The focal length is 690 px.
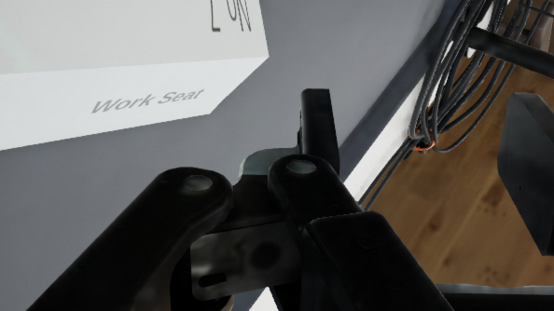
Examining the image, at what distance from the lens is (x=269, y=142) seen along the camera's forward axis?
514mm

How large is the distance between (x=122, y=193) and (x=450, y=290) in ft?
1.01

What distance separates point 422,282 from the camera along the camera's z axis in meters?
0.09

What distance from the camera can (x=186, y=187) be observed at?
0.11 metres

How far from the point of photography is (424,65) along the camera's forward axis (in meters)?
0.70

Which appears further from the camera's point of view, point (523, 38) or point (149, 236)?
point (523, 38)

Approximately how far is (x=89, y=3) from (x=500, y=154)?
0.18 meters

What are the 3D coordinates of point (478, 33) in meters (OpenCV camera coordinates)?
(0.225, -0.136, 0.764)

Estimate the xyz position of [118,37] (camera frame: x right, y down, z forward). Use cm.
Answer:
(-6.7, -5.0, 29.3)

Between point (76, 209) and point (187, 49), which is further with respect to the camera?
point (76, 209)

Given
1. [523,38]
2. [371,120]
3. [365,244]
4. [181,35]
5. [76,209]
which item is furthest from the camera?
[523,38]

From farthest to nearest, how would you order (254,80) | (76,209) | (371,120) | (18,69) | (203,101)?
(371,120) > (254,80) > (203,101) > (76,209) > (18,69)

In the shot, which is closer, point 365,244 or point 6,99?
point 365,244

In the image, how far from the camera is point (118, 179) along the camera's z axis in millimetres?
376

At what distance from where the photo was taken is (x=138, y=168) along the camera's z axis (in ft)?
1.27

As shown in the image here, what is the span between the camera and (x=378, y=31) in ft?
1.98

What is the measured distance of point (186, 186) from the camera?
0.12 meters

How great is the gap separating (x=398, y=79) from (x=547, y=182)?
1.848 ft

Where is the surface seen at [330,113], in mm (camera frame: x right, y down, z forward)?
(12, -9, 147)

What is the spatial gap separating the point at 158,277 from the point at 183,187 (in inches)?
0.80

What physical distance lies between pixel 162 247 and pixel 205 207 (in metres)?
0.01

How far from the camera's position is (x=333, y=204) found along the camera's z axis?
11.0 cm

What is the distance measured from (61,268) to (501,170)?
0.27 m
